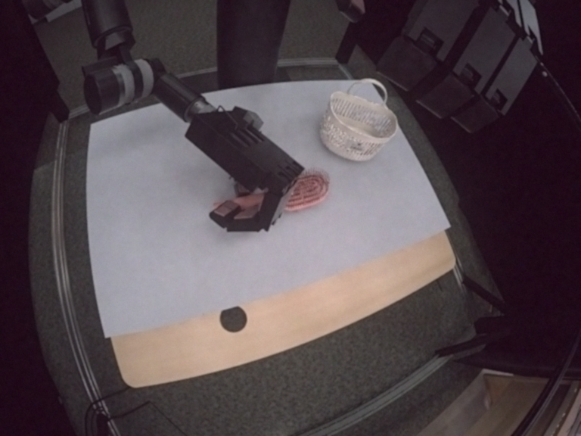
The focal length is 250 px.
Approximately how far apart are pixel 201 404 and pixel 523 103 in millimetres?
2097

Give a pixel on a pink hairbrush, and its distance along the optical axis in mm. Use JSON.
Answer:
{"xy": [304, 186], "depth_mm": 492}

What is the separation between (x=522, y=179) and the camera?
0.927 meters

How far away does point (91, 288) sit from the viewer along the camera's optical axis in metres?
0.914

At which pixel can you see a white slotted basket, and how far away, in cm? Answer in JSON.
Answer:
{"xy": [371, 138], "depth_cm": 47.5}

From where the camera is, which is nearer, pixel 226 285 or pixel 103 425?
pixel 226 285

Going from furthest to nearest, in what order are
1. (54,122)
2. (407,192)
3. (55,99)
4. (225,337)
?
(54,122)
(55,99)
(407,192)
(225,337)

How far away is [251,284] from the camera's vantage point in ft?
1.427

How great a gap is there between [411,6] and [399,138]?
1420 mm

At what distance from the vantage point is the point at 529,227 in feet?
3.138

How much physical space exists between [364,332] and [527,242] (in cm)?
106.6

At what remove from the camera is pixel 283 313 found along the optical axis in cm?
44.8

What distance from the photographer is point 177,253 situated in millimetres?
426

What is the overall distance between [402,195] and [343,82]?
379 millimetres

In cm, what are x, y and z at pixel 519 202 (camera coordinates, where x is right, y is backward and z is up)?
(124.2, -98.5, 8.4)

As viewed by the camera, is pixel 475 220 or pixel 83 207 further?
pixel 475 220

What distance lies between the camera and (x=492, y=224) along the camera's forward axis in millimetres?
1191

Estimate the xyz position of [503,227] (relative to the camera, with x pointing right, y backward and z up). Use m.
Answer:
(1.235, -1.113, -0.055)

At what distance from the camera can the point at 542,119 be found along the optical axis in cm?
73.5
